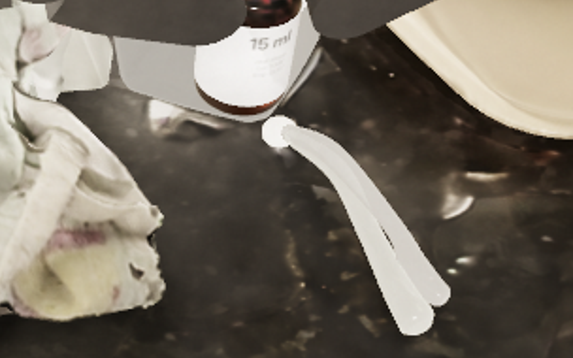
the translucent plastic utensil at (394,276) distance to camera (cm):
37.8
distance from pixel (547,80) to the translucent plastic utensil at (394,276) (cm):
13.2
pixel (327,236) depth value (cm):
40.8
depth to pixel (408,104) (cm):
46.2
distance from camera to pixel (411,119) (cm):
45.5
